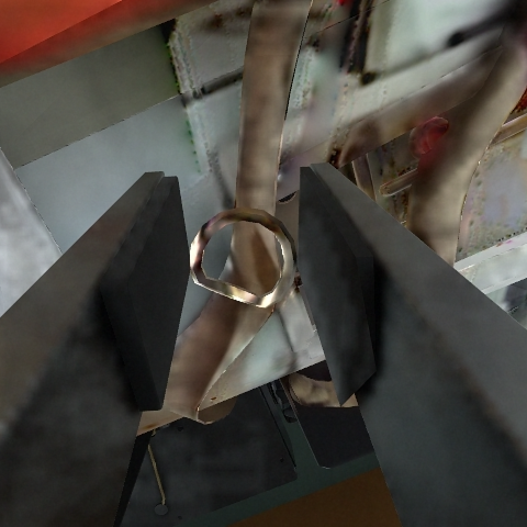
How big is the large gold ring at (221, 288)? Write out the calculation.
Actual size ~ 2.5 cm
Opposite edges: (195, 236), (296, 270)
Size in pixels = sqrt((296 - 195)**2 + (270 - 236)**2) = 107 px
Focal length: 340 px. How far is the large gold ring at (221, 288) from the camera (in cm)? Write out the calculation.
Distance = focal length * actual size / size in pixels = 340 * 2.5 / 107 = 7.9 cm
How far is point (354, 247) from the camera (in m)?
0.041
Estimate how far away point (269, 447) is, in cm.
71.8
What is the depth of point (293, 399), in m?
0.232
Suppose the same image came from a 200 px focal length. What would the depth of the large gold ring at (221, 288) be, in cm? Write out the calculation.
Distance = focal length * actual size / size in pixels = 200 * 2.5 / 107 = 4.7 cm
